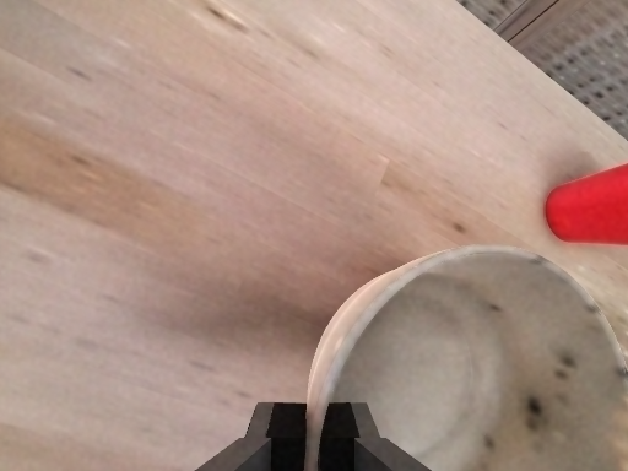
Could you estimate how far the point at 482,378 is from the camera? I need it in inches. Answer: 4.6 in
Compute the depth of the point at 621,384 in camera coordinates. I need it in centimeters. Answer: 8.5 cm
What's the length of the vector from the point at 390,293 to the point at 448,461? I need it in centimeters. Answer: 10.1 cm
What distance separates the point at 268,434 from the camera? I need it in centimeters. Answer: 6.0 cm
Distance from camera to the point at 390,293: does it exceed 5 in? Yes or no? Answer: No
